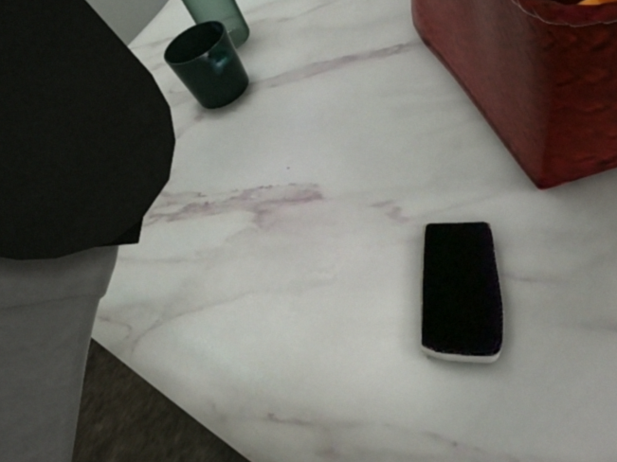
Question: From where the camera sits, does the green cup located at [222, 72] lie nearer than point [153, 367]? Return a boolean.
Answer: false

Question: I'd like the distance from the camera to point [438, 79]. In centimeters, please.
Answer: 46.2 cm

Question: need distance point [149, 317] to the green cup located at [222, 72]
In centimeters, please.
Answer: 33.7 cm

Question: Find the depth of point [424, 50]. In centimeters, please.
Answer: 49.8 cm

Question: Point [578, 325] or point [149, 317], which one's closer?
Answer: point [578, 325]

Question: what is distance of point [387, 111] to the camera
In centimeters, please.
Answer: 46.2 cm

